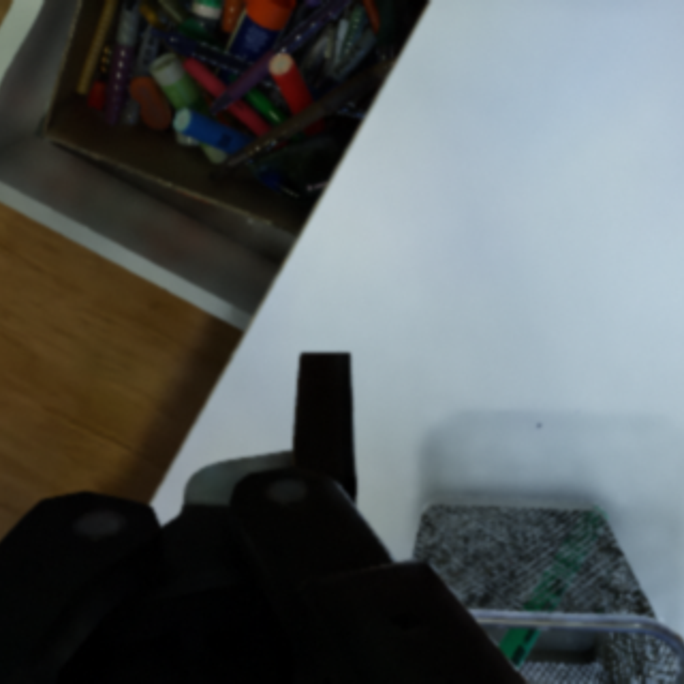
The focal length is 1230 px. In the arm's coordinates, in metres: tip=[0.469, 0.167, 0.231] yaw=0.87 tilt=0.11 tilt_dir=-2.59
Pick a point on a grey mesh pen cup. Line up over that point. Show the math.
Grey mesh pen cup: pixel (578, 638)
Where the gripper would land: (488, 103)
Error right in the image ≈ 0.046 m
Error up in the image ≈ -0.213 m
Image right, in the arm's axes = (cos(yaw), sin(yaw)) = (cos(0.87), sin(0.87)) = (0.645, 0.764)
Image up, in the arm's axes = (-sin(yaw), cos(yaw)) = (-0.764, 0.645)
Move = error right × image right + error up × image up = 0.046 × (0.645, 0.764) + (-0.213) × (-0.764, 0.645) = (0.192, -0.102) m
Target = tip + move = (0.469, 0.167) + (0.192, -0.102) = (0.661, 0.065) m
Length of the move = √(0.192² + (-0.102)²) = 0.217 m
Lined up before moving (within 0.02 m)? 0.217 ≥ 0.02, so no
